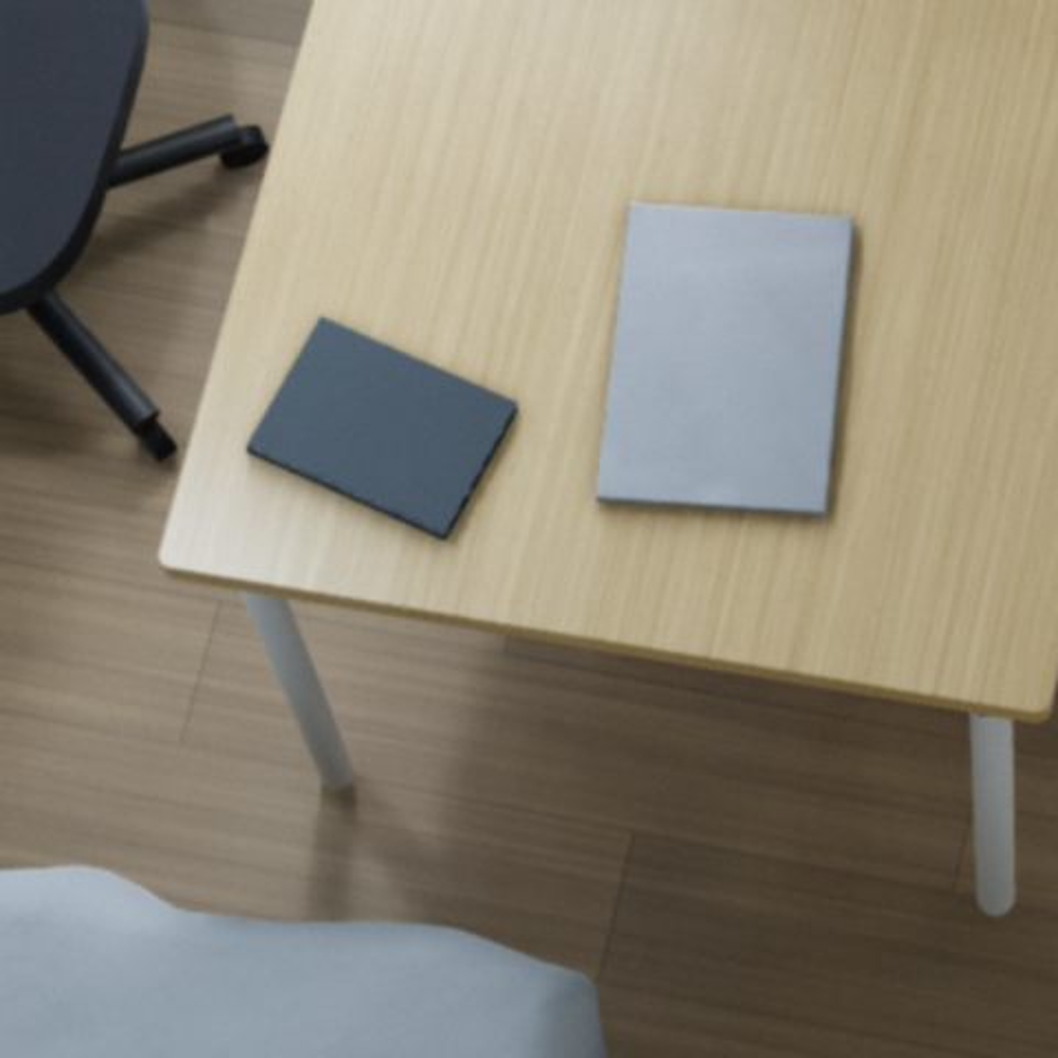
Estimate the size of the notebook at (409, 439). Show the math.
Physical size: about 21.2 cm
Endpoints: (282, 382), (482, 472)
Size in the image = sqrt((482 - 282)^2 + (472 - 382)^2) = 219 px
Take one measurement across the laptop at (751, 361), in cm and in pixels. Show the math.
Physical size: about 21.4 cm
Endpoints: (613, 348), (839, 370)
Size in the image = sqrt((839 - 613)^2 + (370 - 348)^2) = 227 px
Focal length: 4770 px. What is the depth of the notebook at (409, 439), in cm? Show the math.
Depth = focal length * physical size / size in the image = 4770 * 21.2 / 219 = 461.8 cm
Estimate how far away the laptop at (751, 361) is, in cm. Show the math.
Depth = focal length * physical size / size in the image = 4770 * 21.4 / 227 = 449.7 cm
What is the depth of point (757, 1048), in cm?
499.5
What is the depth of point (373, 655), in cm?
517.6
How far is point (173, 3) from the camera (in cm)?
548.6
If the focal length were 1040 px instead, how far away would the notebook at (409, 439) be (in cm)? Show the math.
Depth = focal length * physical size / size in the image = 1040 * 21.2 / 219 = 100.7 cm
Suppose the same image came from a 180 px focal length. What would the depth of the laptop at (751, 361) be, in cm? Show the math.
Depth = focal length * physical size / size in the image = 180 * 21.4 / 227 = 17.0 cm
